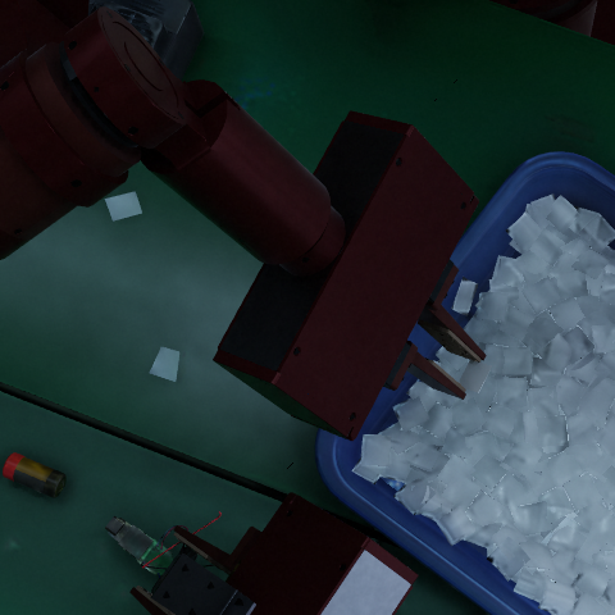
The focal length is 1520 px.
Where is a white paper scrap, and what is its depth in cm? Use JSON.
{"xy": [163, 368], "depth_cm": 92.0}
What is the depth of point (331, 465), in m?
0.868
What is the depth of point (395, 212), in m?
0.731
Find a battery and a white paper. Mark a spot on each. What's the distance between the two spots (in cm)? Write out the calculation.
Battery: at (45, 478), depth ≈ 89.1 cm
White paper: at (475, 377), depth ≈ 83.0 cm
Gap in the image plane ≈ 25.8 cm
Depth gap = 89.1 − 83.0 = 6.1 cm
Distance = √(gap in the image plane² + depth gap²) = √(25.8² + 6.1²) = 26.5 cm
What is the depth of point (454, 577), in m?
0.850
